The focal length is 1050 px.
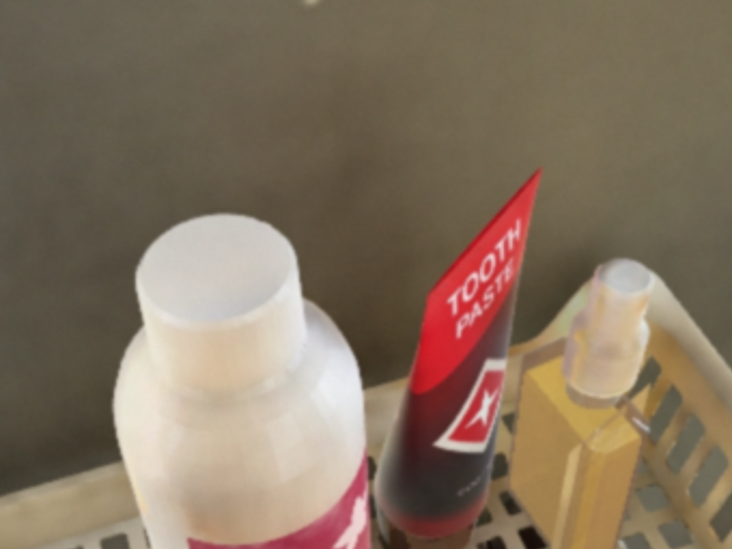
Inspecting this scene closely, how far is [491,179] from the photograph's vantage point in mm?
329

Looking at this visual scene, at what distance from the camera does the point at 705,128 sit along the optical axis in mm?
346

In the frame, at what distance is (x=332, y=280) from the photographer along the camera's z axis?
337 mm

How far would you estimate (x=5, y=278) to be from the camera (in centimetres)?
29.1

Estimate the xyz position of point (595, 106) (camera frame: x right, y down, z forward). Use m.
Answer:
(0.071, -0.052, 0.322)

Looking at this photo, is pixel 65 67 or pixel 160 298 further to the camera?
pixel 65 67

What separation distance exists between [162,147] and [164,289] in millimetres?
80

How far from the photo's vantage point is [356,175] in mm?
309

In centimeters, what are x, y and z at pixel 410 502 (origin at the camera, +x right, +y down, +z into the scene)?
(1.2, 6.5, 30.1)

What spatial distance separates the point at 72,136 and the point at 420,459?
12.4 cm

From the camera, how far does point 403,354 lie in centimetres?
37.5

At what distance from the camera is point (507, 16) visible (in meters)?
0.287

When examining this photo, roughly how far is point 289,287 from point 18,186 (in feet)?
0.330

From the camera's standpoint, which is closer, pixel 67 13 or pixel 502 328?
pixel 67 13

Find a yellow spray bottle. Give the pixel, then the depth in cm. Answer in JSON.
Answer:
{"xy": [554, 457], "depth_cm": 30.0}

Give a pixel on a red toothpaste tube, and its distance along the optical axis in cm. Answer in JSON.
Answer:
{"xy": [474, 328], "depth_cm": 25.7}

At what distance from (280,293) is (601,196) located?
6.92 inches

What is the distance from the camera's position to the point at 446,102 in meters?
0.301

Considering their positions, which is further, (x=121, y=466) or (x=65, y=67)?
(x=121, y=466)
